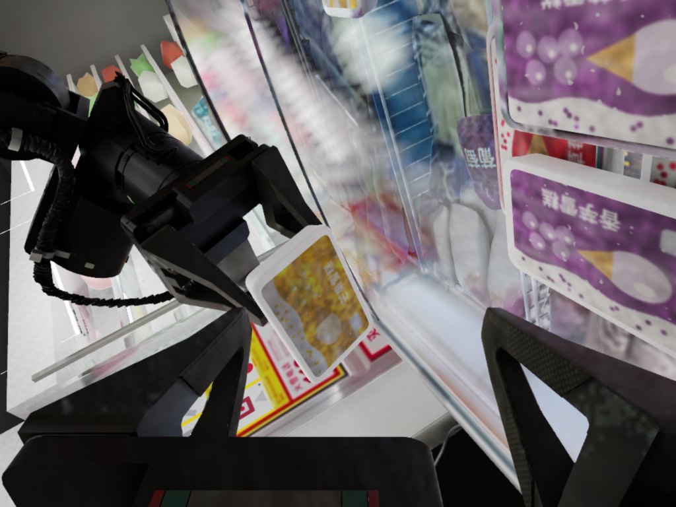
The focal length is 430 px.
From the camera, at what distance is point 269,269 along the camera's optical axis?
237mm

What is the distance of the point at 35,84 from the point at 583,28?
0.960ft

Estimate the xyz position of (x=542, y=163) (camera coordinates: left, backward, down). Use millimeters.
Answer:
(-84, -176, -37)

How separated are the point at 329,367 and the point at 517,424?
6.89 inches

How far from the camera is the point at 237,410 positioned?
135mm

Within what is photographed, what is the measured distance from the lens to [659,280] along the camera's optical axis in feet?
0.483

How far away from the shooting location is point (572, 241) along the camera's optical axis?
0.578 ft

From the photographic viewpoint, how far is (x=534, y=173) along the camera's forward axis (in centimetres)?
17.9

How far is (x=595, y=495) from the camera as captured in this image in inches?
3.62

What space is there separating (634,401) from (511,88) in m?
0.128

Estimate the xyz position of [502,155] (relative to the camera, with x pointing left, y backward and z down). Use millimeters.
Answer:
(-82, -214, -49)

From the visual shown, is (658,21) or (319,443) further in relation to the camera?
(658,21)

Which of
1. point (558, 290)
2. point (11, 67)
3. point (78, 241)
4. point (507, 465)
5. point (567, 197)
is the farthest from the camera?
point (507, 465)

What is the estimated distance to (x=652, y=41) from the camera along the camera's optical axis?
0.117 meters

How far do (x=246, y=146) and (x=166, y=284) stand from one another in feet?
0.352

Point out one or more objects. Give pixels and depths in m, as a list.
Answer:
- glass-topped case (477, 431): 0.608 m

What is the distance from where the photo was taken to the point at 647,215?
141 millimetres

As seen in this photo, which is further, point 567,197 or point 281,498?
point 567,197
